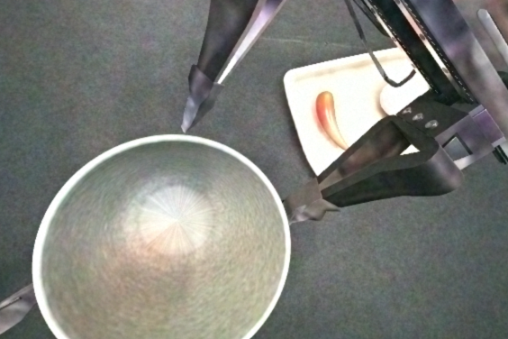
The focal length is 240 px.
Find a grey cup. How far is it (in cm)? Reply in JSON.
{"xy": [165, 233], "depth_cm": 18.9}
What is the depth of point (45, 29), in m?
0.268
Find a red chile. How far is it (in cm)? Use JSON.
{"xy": [325, 119], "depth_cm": 26.7}
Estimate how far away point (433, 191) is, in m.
0.094
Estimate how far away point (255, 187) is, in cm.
13.0
